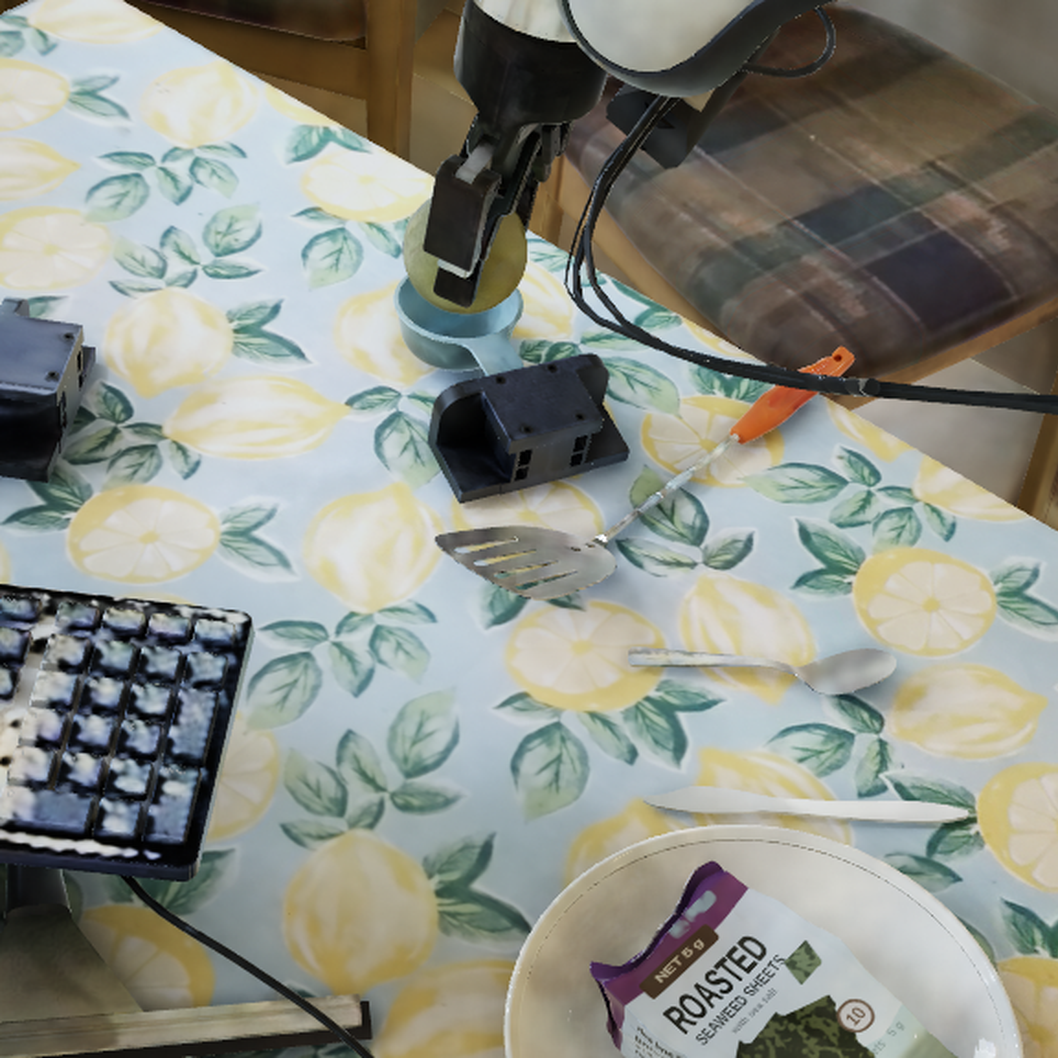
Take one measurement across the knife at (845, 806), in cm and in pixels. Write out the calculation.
True span ~ 15.3 cm
Edges: (646, 797), (967, 813)
Span in the image = sqrt((967 - 646)**2 + (813 - 797)**2) = 321 px
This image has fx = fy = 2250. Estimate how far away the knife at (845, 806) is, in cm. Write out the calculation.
Distance from the camera = focal length * true span / span in the image = 2250 * 15.3 / 321 = 107.2 cm
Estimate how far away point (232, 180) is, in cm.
133.8
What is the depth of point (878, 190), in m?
1.933
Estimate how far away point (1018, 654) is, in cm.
115.2
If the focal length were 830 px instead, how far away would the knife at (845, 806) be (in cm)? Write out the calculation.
Distance from the camera = focal length * true span / span in the image = 830 * 15.3 / 321 = 39.6 cm
